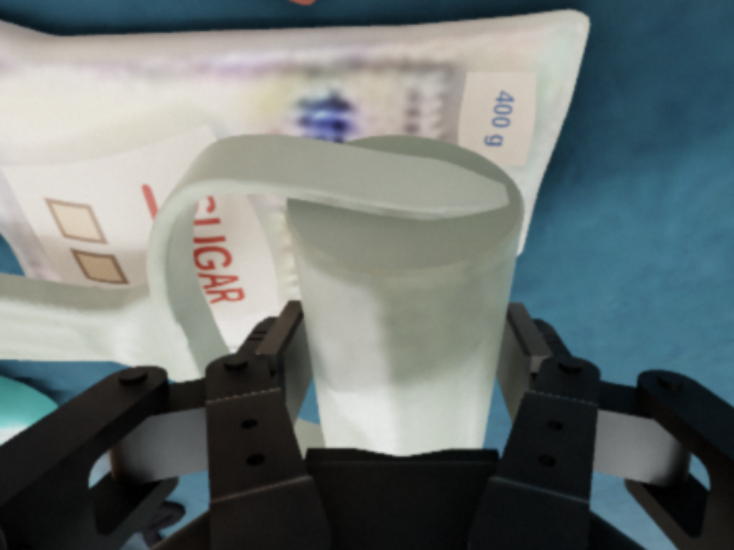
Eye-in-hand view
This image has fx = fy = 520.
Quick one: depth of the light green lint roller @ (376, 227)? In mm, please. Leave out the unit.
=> 103
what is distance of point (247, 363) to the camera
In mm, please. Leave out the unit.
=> 111
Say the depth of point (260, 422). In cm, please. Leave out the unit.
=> 8.3
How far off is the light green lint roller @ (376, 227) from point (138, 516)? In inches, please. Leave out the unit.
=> 2.7
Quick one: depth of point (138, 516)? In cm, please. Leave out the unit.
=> 10.3
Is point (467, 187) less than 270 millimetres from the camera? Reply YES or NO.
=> YES
